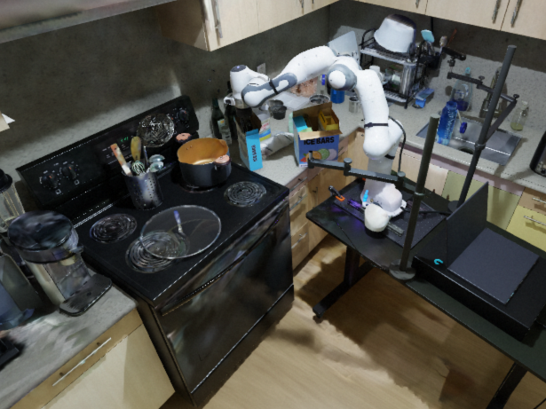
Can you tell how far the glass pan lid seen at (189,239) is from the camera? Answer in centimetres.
159 cm
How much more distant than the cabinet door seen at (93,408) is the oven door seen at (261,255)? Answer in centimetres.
29 cm
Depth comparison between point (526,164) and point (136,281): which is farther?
point (526,164)
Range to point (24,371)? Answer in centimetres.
134 cm
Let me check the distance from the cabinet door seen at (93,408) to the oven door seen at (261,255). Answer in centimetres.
85 cm
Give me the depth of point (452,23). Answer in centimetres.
225 cm
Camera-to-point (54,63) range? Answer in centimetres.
159 cm
